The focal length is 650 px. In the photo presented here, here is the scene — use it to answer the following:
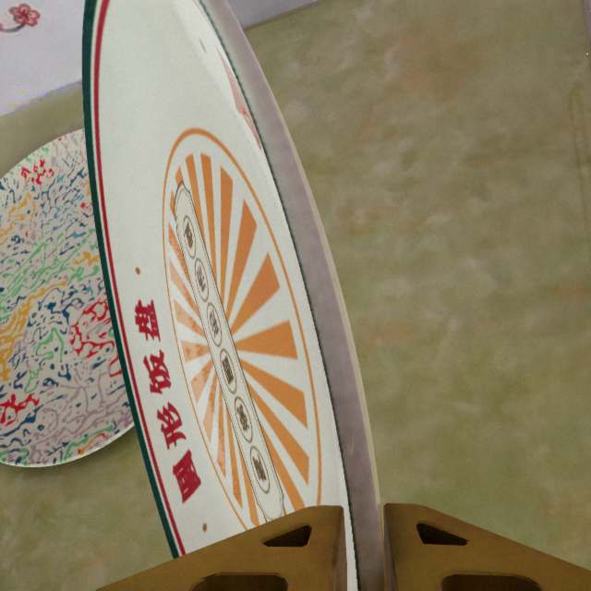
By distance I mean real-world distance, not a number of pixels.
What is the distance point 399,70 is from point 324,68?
0.053 meters

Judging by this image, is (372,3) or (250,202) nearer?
(250,202)

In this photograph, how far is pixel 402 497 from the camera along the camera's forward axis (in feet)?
1.080

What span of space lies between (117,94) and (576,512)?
26.3 centimetres

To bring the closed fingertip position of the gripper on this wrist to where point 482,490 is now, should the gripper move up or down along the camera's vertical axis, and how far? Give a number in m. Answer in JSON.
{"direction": "down", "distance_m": 0.061}

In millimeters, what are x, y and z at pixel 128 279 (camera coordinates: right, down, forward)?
(-57, -6, 221)

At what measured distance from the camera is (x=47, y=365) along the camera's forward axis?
44.4 centimetres

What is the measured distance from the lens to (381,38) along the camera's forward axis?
426 mm

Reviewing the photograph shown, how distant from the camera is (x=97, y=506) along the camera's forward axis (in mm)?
399

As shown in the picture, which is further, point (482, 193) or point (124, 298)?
point (482, 193)

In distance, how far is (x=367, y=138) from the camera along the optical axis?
40.6 cm

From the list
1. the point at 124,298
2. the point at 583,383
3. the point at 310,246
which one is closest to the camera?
the point at 310,246

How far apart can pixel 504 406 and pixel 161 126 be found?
23.2 cm

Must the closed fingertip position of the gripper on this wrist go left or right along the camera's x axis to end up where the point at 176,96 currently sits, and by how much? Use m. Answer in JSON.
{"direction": "left", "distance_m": 0.038}

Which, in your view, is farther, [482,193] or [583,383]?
[482,193]

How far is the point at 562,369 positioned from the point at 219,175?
24.3 centimetres

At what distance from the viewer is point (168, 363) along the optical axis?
8.47 inches

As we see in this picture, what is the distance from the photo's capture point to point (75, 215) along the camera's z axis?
48.0 cm

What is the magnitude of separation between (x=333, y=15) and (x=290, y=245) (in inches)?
15.41

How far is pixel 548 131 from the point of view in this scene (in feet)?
1.181

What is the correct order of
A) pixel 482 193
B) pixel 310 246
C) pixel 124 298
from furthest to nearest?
pixel 482 193
pixel 124 298
pixel 310 246

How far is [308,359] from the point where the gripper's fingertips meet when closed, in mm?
29

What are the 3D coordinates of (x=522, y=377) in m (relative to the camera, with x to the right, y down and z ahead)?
(0.114, 0.041, 0.324)

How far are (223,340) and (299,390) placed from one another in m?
0.041

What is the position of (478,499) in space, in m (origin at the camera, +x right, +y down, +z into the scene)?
(0.089, 0.099, 0.315)

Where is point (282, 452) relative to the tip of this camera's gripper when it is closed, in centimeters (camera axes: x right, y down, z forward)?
(-1.3, -0.2, 3.8)

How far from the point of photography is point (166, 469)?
21.8cm
